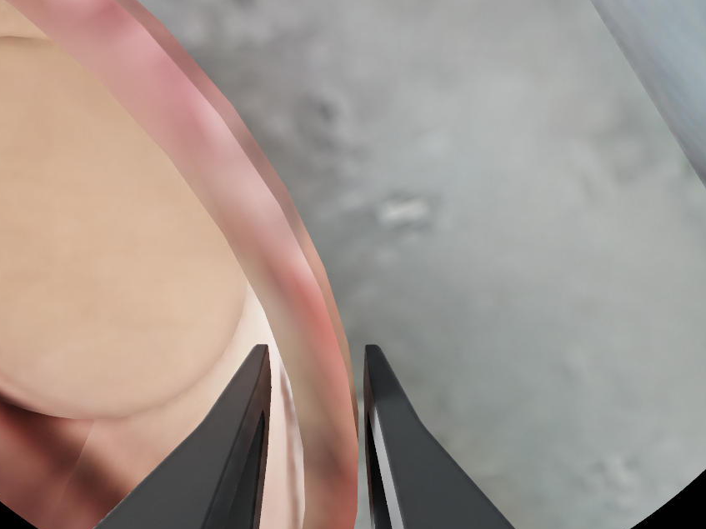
Range to the spot at <113, 366>?
1: 14.5 in 2: 10.0 in
Answer: 2: 10.0 in
What is the distance between the camera and the spot at <156, 177>?
1: 2.1 in 2: 5.3 in 3: 8.4 in 4: 3.3 in
Answer: 3: 8.4 in
The spot at <156, 177> to the spot at <287, 146>, how far?
1: 0.8 in 2: 4.6 in 3: 2.5 in 4: 1.4 in
Answer: 3: 2.5 in
In this picture, how far from the camera is the spot at <386, 266>?
1: 52.0 in 2: 23.8 in 3: 113.8 in 4: 10.9 in
Answer: 4: 10.9 in
So how far away from us is the spot at <498, 55> in this picture?
1: 9.0 in 2: 4.2 in
Answer: 1: 9.0 in
Please report the distance between the lens and the spot at <194, 301>.
1: 29.6 in 2: 52.9 in 3: 9.3 in 4: 16.6 in
Answer: 3: 9.3 in
Tell me the distance from the viewpoint to the spot at <287, 146>.
1: 10.0 in 2: 33.4 in 3: 18.3 in 4: 5.5 in
Answer: 1: 10.0 in
Estimate the distance between the camera and the spot at <118, 176>.
1: 8.4 in 2: 88.4 in 3: 18.5 in 4: 40.4 in
Answer: 1: 8.4 in
